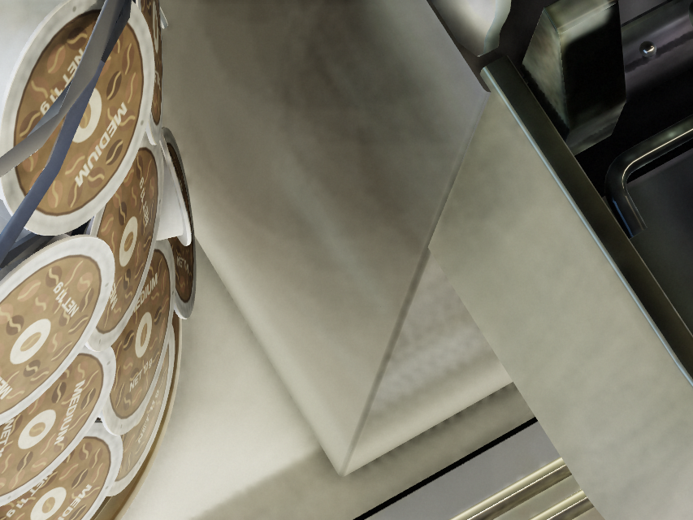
Can you tell how far the surface at (496, 180) is from the camera (centimeters)? Round it. Just the number.

46

Depth reading at the surface at (400, 447) (centimeters)? Round it. Just the number.

72

What distance is the surface at (275, 134) from the camera at (centimeters)? Round it. Just the number.

59

the depth at the coffee pod basket at (108, 15) (centimeters)? Round it. Just the number.

45

In the actual world, the coffee pod basket at (108, 15) is how far from the surface at (367, 208) (centimeters)? Round it. Just the number.

11

Estimate the distance from the camera to the surface at (367, 208). Measure in centimeters. Round it. Just the number.

55

